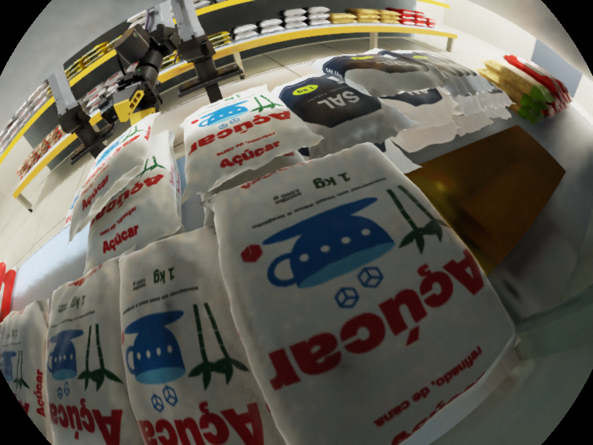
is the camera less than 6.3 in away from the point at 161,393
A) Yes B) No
A
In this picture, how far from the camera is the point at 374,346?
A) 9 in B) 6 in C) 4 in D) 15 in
C
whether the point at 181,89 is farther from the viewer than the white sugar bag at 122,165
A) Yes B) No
A
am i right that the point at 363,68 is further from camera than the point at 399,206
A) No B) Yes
B
